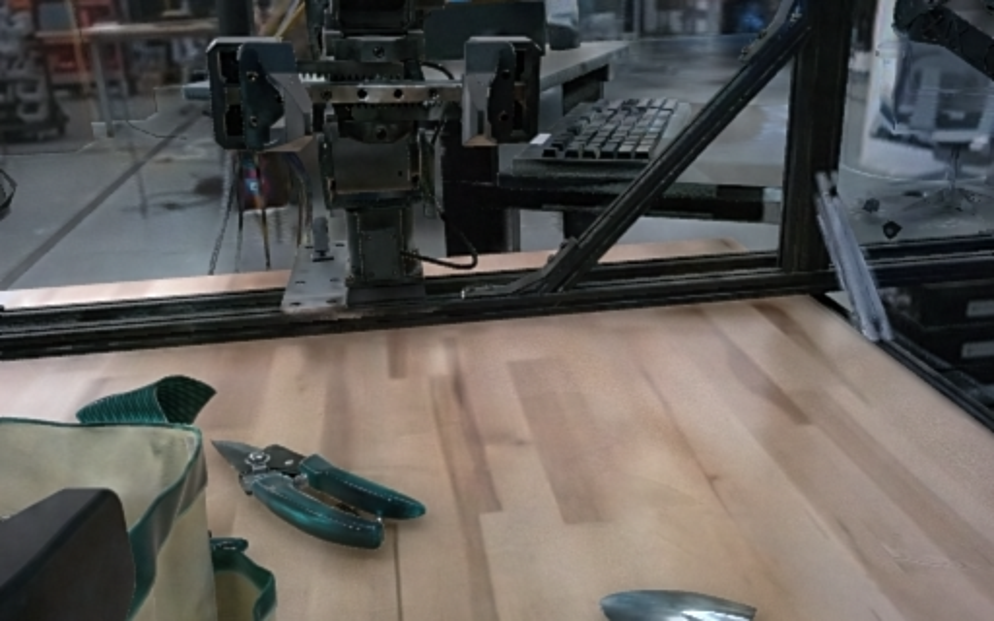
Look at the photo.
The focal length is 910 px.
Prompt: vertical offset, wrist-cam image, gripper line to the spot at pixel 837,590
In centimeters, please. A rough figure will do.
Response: Looks like 24 centimetres down.

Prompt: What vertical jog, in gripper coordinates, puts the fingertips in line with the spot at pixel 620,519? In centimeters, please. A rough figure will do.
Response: You'd move 25 centimetres down.

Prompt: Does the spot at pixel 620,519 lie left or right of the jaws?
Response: right

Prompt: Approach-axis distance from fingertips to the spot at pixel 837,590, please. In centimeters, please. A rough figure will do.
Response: 27 centimetres ahead.

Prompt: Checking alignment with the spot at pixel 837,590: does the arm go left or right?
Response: Right!

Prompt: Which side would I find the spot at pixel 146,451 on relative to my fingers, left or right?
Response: Left for the spot at pixel 146,451.

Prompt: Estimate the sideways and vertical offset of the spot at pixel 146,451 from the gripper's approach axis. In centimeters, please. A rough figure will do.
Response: Move 12 centimetres left and 11 centimetres down.

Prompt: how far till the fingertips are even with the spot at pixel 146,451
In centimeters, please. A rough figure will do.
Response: 19 centimetres or so.

